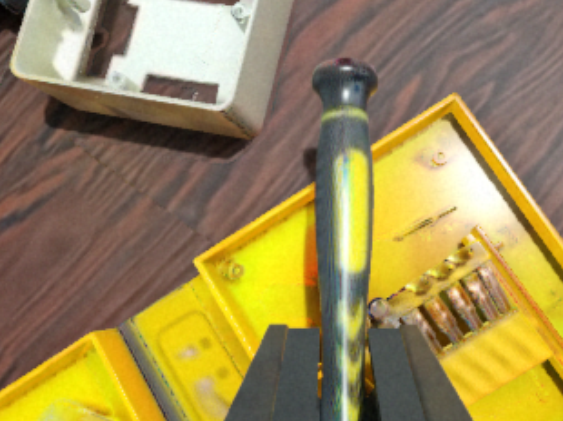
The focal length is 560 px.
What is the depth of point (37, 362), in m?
0.205
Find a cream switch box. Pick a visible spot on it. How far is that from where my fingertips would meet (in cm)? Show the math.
Where the fingertips would meet: at (343, 374), depth ≈ 13.2 cm
Cream switch box: at (237, 51), depth ≈ 20.9 cm
Forward = object depth − fingertip depth = 20.9 − 13.2 = 7.7 cm
Right of the fingertips ≈ -3.8 cm
Down from the fingertips ≈ -9.8 cm
Straight-line distance = √(forward² + right² + down²) = √(7.7² + (-3.8)² + (-9.8)²) = 13.0 cm
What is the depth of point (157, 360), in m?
0.194
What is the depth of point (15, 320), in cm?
20.8
